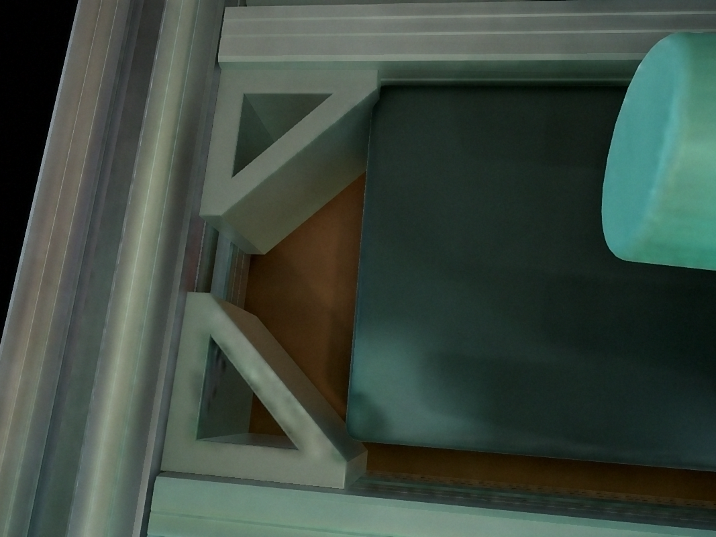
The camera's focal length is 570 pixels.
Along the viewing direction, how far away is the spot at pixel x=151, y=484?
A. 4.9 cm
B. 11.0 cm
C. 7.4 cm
B. 11.0 cm
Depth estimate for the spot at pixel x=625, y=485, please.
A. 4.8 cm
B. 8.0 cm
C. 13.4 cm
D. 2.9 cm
C. 13.4 cm
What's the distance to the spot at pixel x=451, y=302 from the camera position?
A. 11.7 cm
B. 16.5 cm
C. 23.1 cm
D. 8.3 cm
A. 11.7 cm
